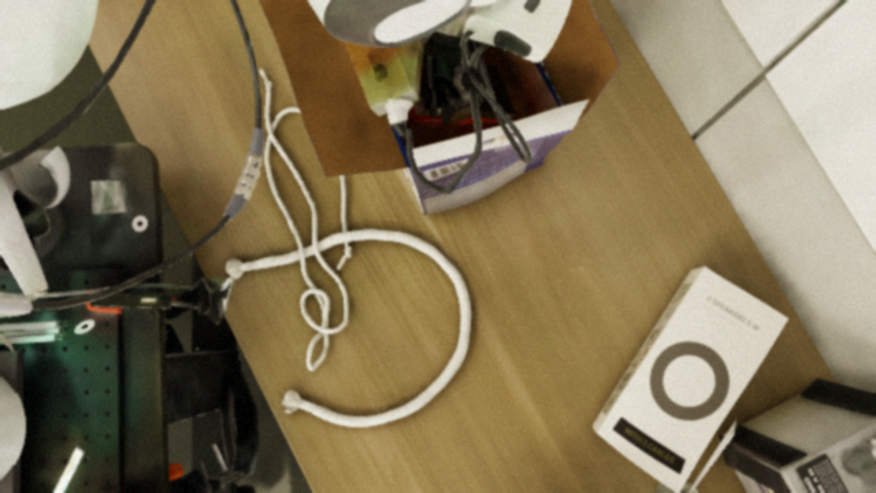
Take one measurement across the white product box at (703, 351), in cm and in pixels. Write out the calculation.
Real size: about 23.4 cm
Edge pixels: (633, 462), (742, 290)
Size in the image = sqrt((742 - 633)^2 + (462 - 290)^2) = 204 px
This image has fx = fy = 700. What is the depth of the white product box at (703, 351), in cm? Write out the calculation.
Distance = focal length * real size / size in the image = 700 * 23.4 / 204 = 80.3 cm
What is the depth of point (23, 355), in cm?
79.5
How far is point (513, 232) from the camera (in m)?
0.900
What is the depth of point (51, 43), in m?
0.295
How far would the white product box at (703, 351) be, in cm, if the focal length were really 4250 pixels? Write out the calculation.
Distance = focal length * real size / size in the image = 4250 * 23.4 / 204 = 487.5 cm
